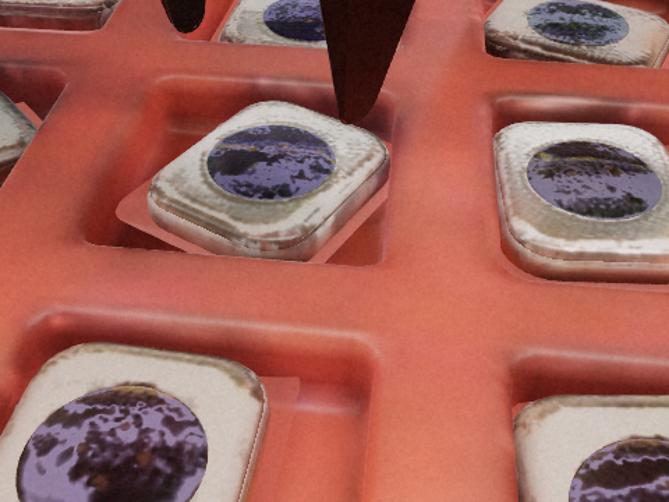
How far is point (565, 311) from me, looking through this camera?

13.3 cm

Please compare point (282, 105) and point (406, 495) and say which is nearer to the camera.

point (406, 495)

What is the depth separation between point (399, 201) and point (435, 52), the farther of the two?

4.1 cm

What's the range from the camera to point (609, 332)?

13.0 cm

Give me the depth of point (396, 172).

16.2 cm

